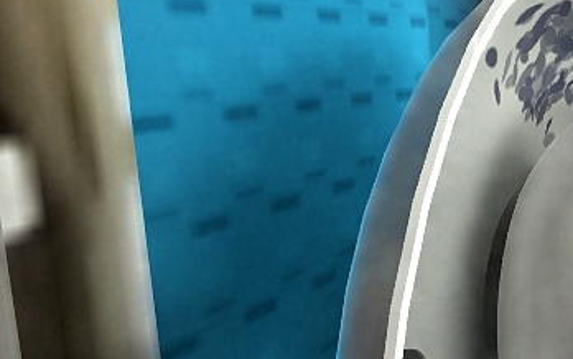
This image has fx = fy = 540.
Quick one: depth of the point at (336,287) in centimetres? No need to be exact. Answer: About 17 centimeters.
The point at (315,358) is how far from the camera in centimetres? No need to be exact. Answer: About 16 centimeters.
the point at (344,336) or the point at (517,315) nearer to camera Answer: The point at (344,336).
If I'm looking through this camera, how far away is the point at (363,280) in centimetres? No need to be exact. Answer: About 7 centimeters.
